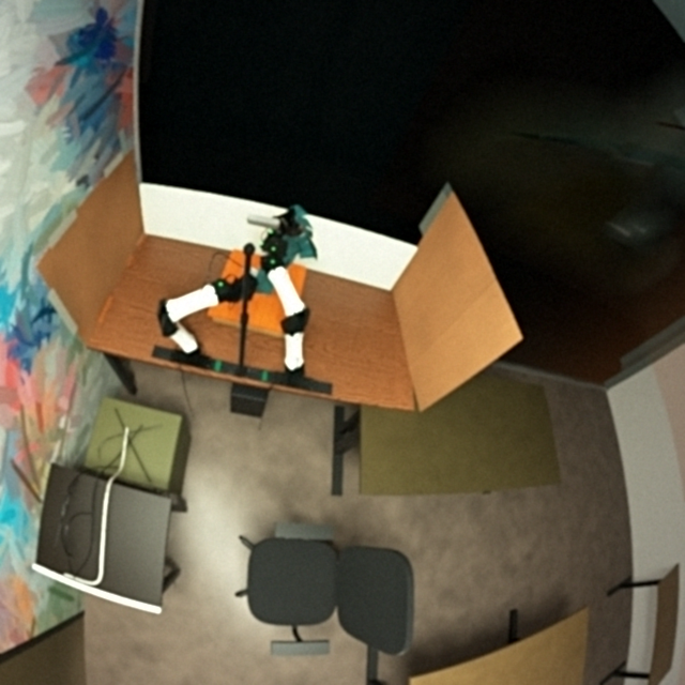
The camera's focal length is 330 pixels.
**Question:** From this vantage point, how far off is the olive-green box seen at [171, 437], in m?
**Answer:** 1.49

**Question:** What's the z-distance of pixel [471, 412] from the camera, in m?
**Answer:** 1.86

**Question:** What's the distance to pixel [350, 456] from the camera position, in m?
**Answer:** 2.26

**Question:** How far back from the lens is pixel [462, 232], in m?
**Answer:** 1.42

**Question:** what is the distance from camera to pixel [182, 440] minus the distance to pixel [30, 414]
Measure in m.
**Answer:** 0.74

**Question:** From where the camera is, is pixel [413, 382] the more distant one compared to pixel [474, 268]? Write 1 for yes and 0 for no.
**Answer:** 1

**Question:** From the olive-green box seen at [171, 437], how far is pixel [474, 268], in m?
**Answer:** 1.65

